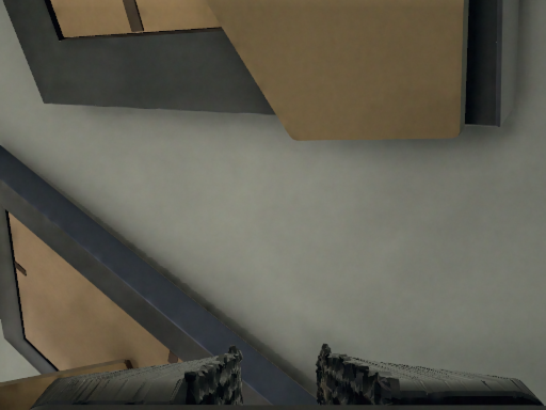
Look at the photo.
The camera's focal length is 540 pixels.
Laterally, point (54, 21) lies away from the gripper tips by 6.5 centimeters left.
Relative to the jaws and in their own frame, point (21, 204) is 10.6 centimeters left, 3.6 centimeters up and 8.1 centimeters forward.
The hand-frame displacement from the fingertips to point (346, 226) is 1.8 centimeters right, 4.1 centimeters up and 0.6 centimeters forward.
To bring the jaws onto point (54, 21) vertically in the wrist view, the gripper should travel 9.8 centimeters up.
